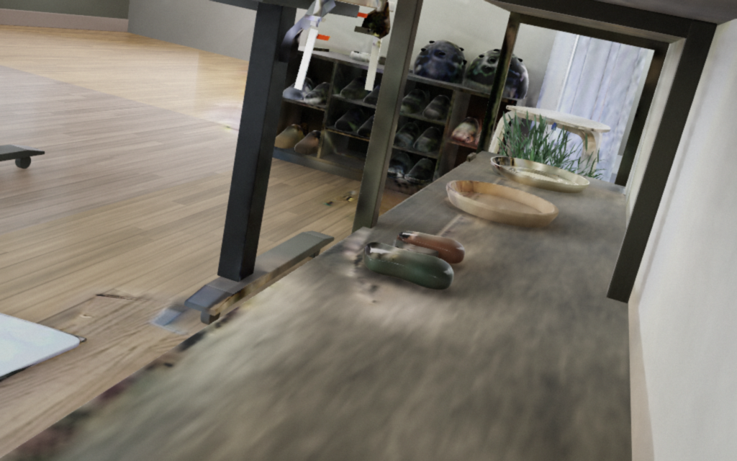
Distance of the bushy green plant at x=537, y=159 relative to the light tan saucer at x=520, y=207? They're about 0.85 m apart.
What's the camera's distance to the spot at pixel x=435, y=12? 3.18 m from the camera.
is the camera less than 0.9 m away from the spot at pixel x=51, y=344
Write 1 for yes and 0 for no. 0
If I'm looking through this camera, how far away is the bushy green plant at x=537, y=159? Looks like 2.01 m.
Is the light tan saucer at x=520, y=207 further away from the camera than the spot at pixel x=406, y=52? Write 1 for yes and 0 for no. 1
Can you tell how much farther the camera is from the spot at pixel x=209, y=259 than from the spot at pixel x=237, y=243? The gap is 0.31 m.
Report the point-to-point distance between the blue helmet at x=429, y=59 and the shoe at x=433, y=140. Straight line: 0.32 m.
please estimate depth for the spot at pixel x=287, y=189 The spot at pixel x=287, y=189 sits about 2.71 m away.
